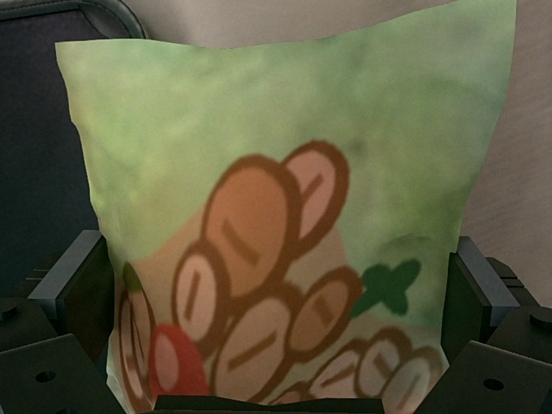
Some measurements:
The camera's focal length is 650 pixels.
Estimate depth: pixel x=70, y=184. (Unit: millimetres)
Close to 247 millimetres.
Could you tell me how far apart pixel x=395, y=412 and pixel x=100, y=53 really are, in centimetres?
approx 10 centimetres
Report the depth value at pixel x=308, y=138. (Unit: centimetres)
I'd say 13 centimetres.
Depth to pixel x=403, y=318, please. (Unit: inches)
About 5 inches from the camera.
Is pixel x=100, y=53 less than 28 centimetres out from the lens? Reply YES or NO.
YES
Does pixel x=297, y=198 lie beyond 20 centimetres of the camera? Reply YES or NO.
NO
